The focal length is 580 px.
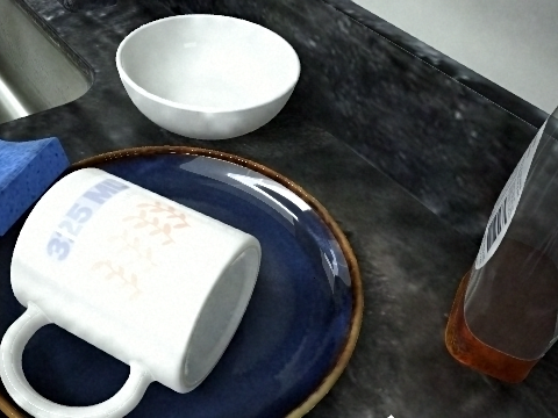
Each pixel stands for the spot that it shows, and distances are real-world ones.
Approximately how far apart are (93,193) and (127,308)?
2.35 inches

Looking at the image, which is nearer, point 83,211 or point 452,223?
point 83,211

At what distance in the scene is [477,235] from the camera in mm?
397

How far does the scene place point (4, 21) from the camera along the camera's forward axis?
0.65m

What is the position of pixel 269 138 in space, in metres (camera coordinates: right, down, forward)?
(-0.008, -0.056, 0.458)

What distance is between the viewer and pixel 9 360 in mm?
259

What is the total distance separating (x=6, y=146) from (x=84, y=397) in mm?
162

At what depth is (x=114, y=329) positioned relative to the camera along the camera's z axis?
0.822 ft

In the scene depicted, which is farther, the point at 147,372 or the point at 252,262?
the point at 252,262

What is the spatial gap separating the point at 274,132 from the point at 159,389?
239 mm

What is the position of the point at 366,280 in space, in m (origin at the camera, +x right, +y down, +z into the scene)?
(0.055, 0.045, 0.367)

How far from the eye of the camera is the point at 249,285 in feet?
1.00

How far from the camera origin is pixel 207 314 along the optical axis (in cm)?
26.1

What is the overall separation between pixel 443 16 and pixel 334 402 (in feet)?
0.80

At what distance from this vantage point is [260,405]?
0.937 ft

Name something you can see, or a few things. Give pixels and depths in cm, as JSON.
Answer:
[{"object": "small white bowl", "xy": [222, 77], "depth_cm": 49.3}, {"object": "white printed mug", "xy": [178, 300], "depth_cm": 24.1}]

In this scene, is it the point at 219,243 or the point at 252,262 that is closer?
the point at 219,243

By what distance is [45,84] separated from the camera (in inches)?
24.17
